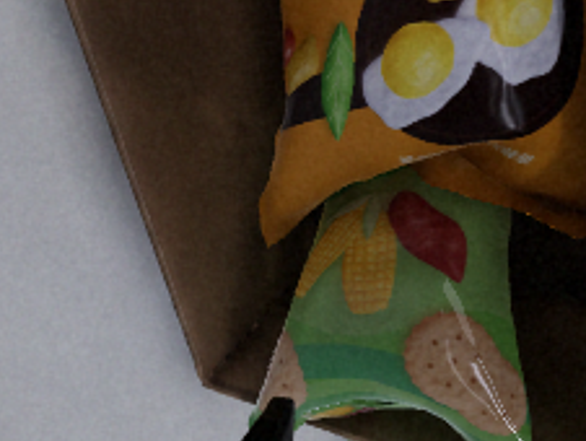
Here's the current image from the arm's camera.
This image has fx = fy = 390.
Operator: does the point at (475, 356) sit further than 10 in away from the lens
Return JSON.
Robot: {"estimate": false}
Operator: Estimate the distance between the camera and the point at (561, 164). Report lengths in inches. Return JSON.
Robot: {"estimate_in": 5.3}
Operator: please estimate depth for the point at (273, 429)
Report lengths in inches. Return JSON.
Robot: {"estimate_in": 3.3}
